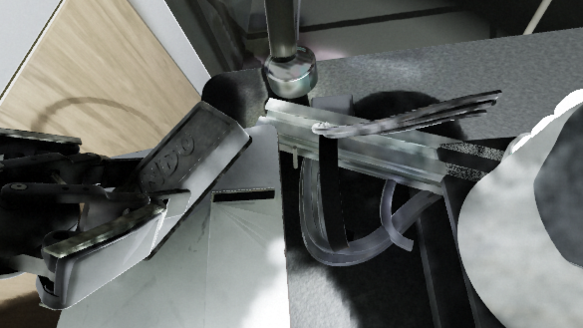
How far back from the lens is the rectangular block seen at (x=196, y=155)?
~23.7 centimetres
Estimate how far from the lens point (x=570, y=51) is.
~36.7 centimetres
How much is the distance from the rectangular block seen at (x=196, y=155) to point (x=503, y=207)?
~21.2 centimetres
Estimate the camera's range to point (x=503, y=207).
~17.9 centimetres
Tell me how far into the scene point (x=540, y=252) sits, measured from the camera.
~14.9 centimetres
